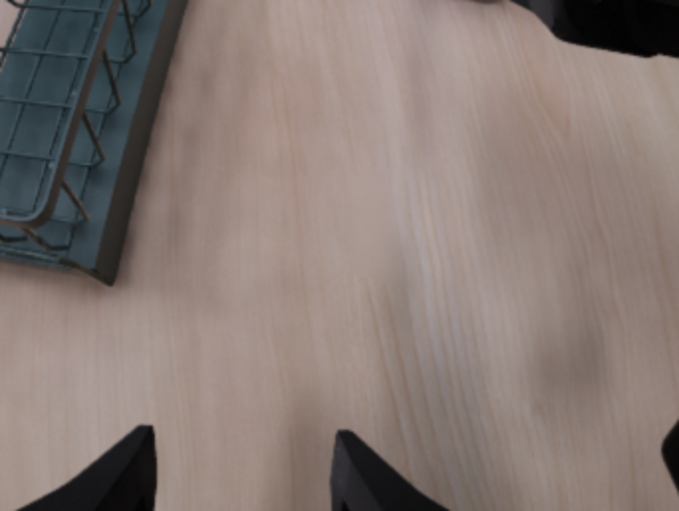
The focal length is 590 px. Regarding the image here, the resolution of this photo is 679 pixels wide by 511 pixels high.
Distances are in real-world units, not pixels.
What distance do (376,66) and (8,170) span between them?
0.197 meters

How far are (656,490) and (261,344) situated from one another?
0.738ft

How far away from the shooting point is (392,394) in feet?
0.873

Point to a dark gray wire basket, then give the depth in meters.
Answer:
(78, 42), 0.267 meters

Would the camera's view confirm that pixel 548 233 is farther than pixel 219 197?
Yes

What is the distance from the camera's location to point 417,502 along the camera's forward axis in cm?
7.9

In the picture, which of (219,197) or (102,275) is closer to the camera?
(102,275)

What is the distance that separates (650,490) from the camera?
27.3 centimetres

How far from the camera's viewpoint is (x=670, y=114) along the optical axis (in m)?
0.335

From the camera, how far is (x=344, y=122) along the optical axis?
29.7 centimetres

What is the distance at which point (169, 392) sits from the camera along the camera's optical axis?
9.88 inches

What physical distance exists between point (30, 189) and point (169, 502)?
0.510 ft

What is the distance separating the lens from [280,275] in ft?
0.893

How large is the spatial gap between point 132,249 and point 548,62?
25.8cm

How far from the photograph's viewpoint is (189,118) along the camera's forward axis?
28.5 cm

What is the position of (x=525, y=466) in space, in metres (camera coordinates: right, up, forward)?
(0.091, -0.101, 0.267)

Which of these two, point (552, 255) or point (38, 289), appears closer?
point (38, 289)

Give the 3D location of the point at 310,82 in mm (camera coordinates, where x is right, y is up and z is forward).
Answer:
(-14, 90, 300)
